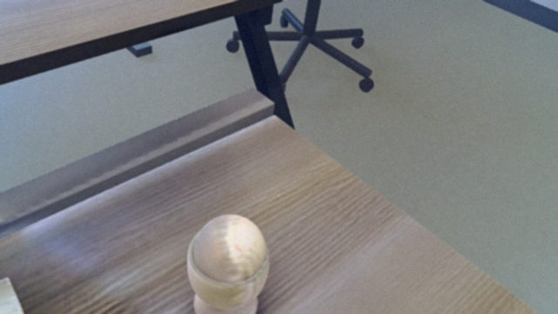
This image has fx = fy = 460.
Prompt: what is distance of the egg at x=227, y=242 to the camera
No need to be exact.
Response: 10 inches

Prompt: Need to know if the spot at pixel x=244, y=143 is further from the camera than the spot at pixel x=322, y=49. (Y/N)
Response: N

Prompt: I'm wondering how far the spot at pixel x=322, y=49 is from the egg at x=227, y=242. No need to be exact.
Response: 68 inches

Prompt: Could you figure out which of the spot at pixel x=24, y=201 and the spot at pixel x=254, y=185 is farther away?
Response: the spot at pixel x=254, y=185

